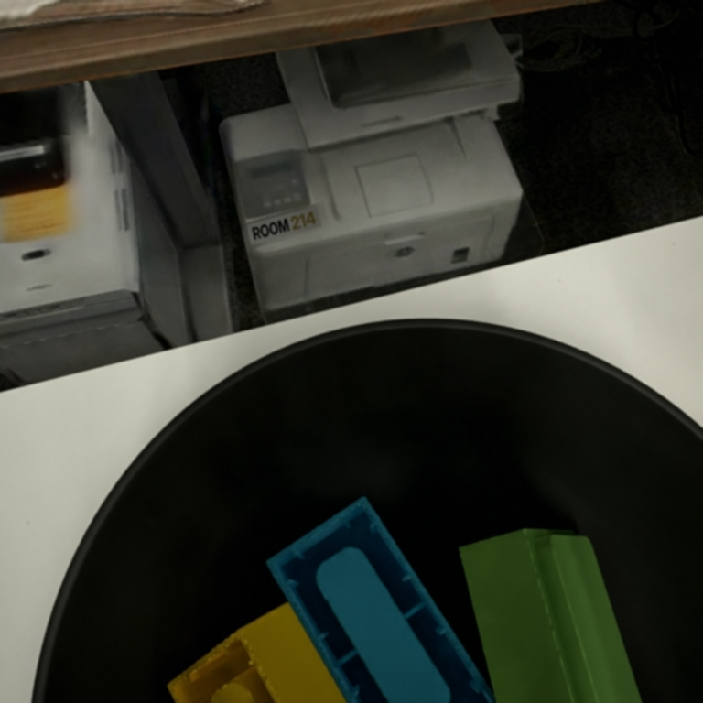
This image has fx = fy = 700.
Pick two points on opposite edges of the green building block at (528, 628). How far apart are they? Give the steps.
Physical size ≈ 3.6 cm
Opposite edges: (481, 640), (611, 608)
Size in the image = √((611 − 481)² + (640 − 608)²) = 134 px
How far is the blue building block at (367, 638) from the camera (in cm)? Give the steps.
Physical size ≈ 3.1 cm
Opposite edges: (326, 666), (431, 598)
Size in the image = √((431 − 326)² + (666 − 598)²) = 125 px
Depth = focal length × physical size ÷ size in the image = 700 × 3.1 ÷ 125 = 17.4 cm
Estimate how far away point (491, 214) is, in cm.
96.1
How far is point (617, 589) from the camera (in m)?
0.20
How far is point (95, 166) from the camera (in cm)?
85.6
